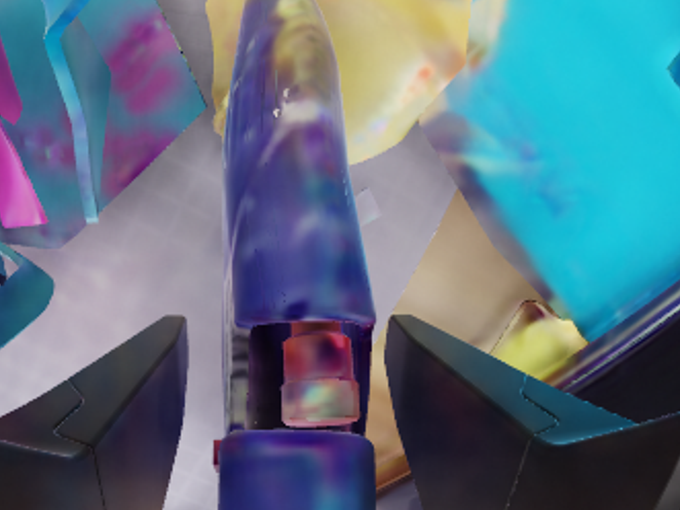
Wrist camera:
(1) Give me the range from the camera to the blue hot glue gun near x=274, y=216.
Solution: about 8.6 centimetres
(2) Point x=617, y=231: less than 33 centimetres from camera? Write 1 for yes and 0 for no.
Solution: 1
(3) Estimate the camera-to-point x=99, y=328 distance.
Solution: about 15.6 centimetres
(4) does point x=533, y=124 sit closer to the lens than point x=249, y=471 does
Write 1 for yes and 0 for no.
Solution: 0
